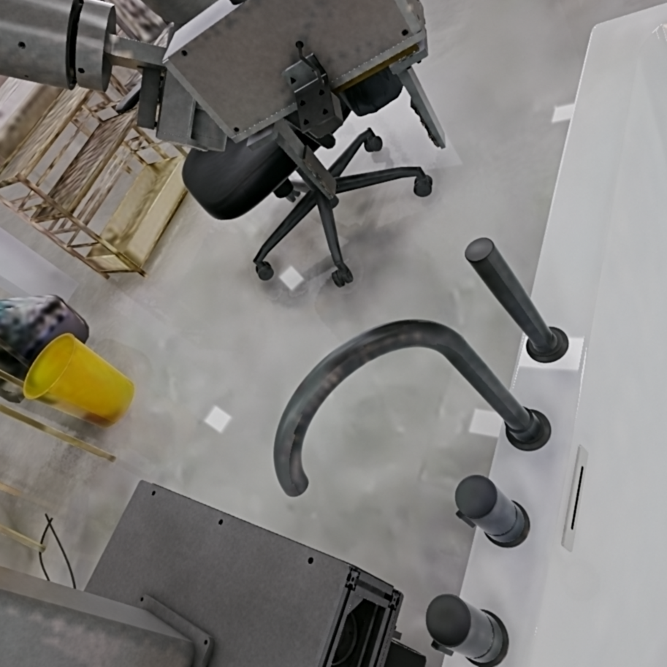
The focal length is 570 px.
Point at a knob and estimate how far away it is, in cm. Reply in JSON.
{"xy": [483, 498], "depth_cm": 50.9}
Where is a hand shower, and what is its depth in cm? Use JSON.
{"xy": [476, 251], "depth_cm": 53.1}
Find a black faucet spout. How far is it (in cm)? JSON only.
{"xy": [383, 342], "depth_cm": 43.4}
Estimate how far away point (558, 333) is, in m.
0.637
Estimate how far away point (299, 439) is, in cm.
44.1
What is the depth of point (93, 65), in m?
0.574
